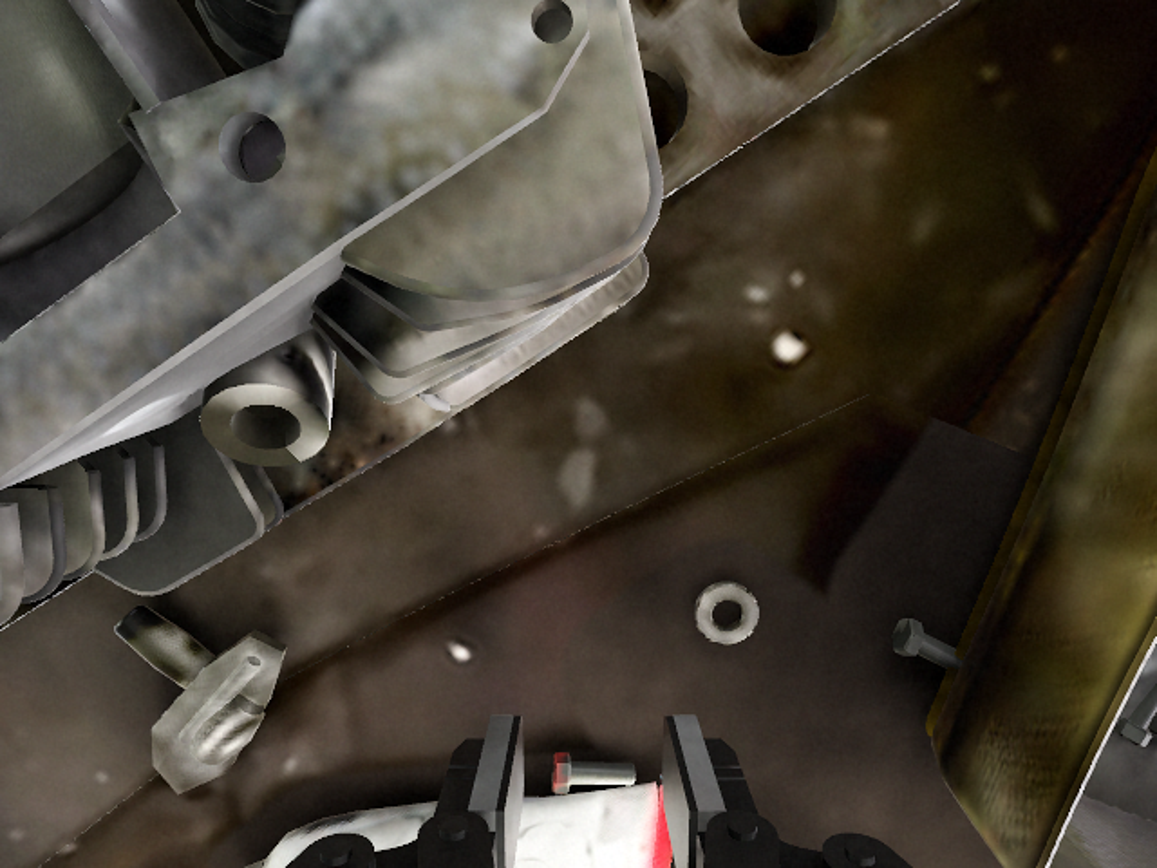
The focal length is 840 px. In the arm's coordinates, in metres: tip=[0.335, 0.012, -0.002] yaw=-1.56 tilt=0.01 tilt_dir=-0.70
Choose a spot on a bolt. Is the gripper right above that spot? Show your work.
Bolt: at (566, 773)
Where the gripper would land: (591, 711)
Error right in the picture ≈ -0.006 m
Error up in the picture ≈ -0.012 m
Picture right, in the arm's axes = (cos(yaw), sin(yaw)) = (cos(-1.56), sin(-1.56)) = (0.011, -1.000)
Picture up, in the arm's axes = (-sin(yaw), cos(yaw)) = (1.000, 0.011)
Move = error right × picture right + error up × picture up = -0.006 × (0.011, -1.000) + (-0.012) × (1.000, 0.011) = (-0.012, 0.006) m
New position = tip + move = (0.335, 0.012) + (-0.012, 0.006) = (0.323, 0.018) m
Length of the move = √((-0.012)² + 0.006²) = 0.013 m
Lined up (within 0.02 m)? 0.013 < 0.02, so yes
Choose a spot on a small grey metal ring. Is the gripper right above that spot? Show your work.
Small grey metal ring: at (707, 599)
Where the gripper would land: (591, 711)
Error right in the picture ≈ 0.027 m
Error up in the picture ≈ 0.030 m
Picture right, in the arm's axes = (cos(yaw), sin(yaw)) = (cos(-1.56), sin(-1.56)) = (0.011, -1.000)
Picture up, in the arm's axes = (-sin(yaw), cos(yaw)) = (1.000, 0.011)
Move = error right × picture right + error up × picture up = 0.027 × (0.011, -1.000) + 0.030 × (1.000, 0.011) = (0.030, -0.027) m
New position = tip + move = (0.335, 0.012) + (0.030, -0.027) = (0.365, -0.015) m
Length of the move = √(0.030² + (-0.027)²) = 0.040 m
Lined up (within 0.02 m)? 0.040 ≥ 0.02, so no
